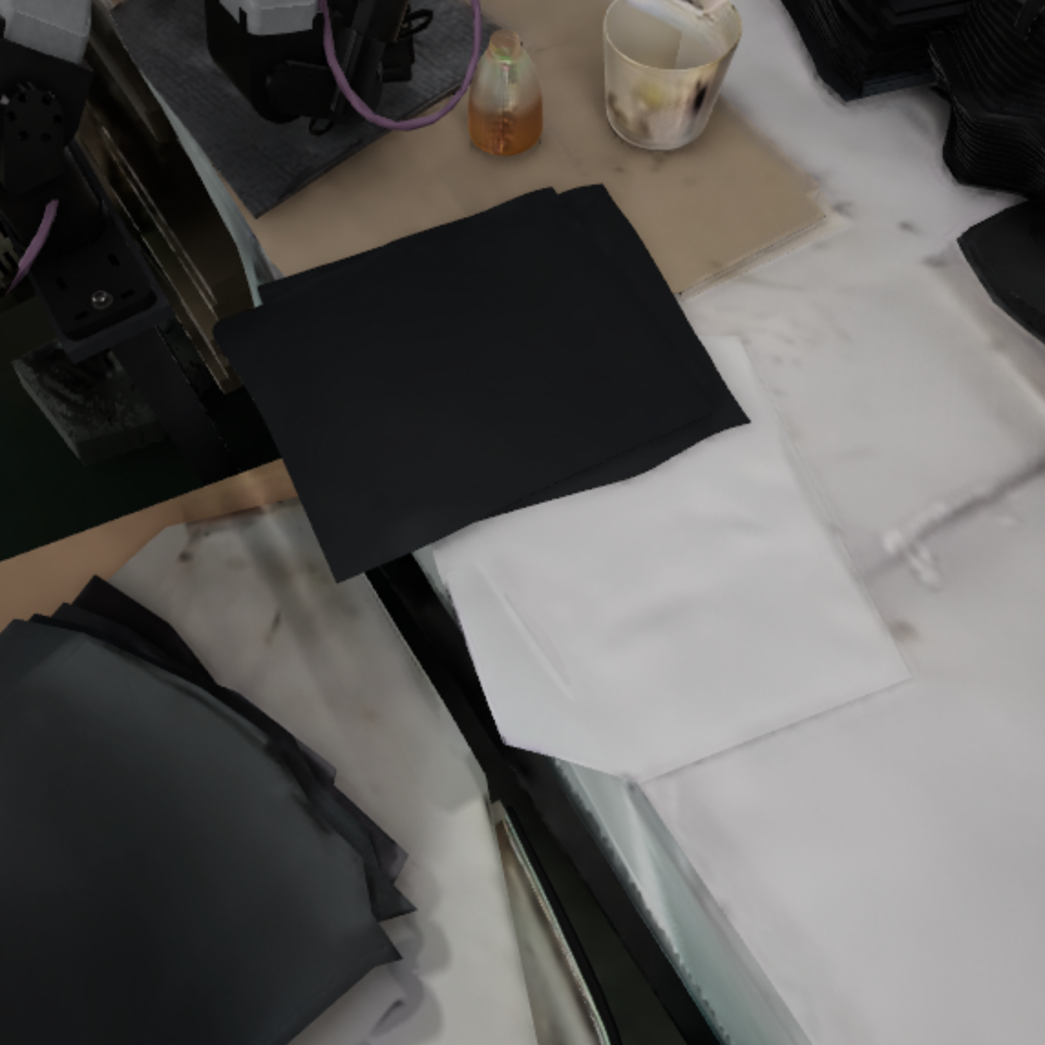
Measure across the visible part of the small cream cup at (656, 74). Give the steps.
Physical span ≈ 9.9 cm
Edge pixels: (605, 74), (725, 74)
Span in pixels = 725 − 605 = 120 px
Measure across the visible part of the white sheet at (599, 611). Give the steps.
Physical span ≈ 28.2 cm
Edge pixels: (477, 674), (820, 499)
Span in pixels = √((820 − 477)² + (674 − 499)²) = 385 px
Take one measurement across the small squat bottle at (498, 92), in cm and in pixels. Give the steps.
Physical span ≈ 6.0 cm
Edge pixels: (469, 92), (540, 92)
Span in pixels = 540 − 469 = 71 px
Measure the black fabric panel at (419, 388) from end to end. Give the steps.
Physical span ≈ 31.3 cm
Edge pixels: (279, 453), (630, 291)
Span in pixels = √((630 − 279)² + (453 − 291)²) = 387 px
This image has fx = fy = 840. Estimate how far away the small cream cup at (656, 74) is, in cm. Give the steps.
Distance = focal length × physical span ÷ span in pixels = 840 × 9.9 ÷ 120 = 69.3 cm
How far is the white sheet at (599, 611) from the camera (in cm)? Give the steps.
Distance = focal length × physical span ÷ span in pixels = 840 × 28.2 ÷ 385 = 61.5 cm
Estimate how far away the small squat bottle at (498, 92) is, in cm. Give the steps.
Distance = focal length × physical span ÷ span in pixels = 840 × 6.0 ÷ 71 = 71.0 cm
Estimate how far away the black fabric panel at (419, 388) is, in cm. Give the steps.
Distance = focal length × physical span ÷ span in pixels = 840 × 31.3 ÷ 387 = 67.9 cm
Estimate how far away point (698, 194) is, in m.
0.732
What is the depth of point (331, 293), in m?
0.700
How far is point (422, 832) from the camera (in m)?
0.666
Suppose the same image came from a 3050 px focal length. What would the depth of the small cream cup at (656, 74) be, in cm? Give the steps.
Distance = focal length × physical span ÷ span in pixels = 3050 × 9.9 ÷ 120 = 251.6 cm
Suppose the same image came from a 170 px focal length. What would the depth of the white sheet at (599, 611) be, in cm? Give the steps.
Distance = focal length × physical span ÷ span in pixels = 170 × 28.2 ÷ 385 = 12.5 cm
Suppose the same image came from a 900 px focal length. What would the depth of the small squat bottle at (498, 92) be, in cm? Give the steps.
Distance = focal length × physical span ÷ span in pixels = 900 × 6.0 ÷ 71 = 76.1 cm
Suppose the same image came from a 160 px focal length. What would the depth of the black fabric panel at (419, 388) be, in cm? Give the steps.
Distance = focal length × physical span ÷ span in pixels = 160 × 31.3 ÷ 387 = 12.9 cm
